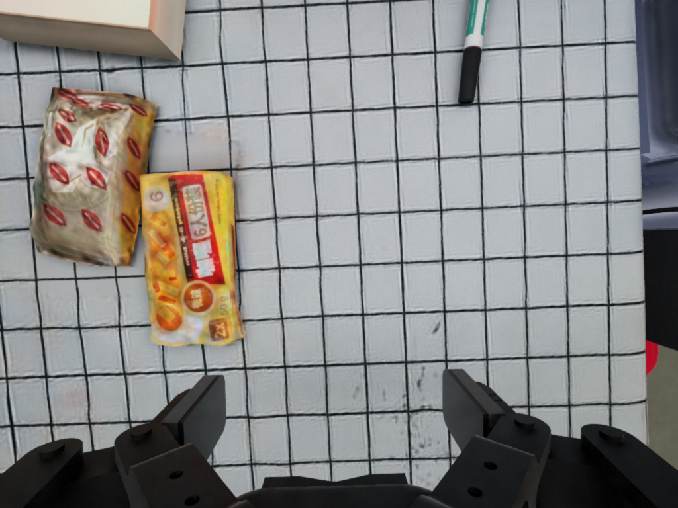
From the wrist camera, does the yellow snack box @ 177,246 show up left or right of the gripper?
left
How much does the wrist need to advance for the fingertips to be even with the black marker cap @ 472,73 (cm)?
16.6cm
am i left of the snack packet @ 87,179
nope
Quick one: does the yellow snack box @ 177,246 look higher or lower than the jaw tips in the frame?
higher
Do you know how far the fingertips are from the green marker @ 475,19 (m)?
0.322m
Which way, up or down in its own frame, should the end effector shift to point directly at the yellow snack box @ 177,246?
up
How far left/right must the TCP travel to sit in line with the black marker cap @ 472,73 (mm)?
right 119mm
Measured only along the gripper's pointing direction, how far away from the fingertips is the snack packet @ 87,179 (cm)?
16.4cm
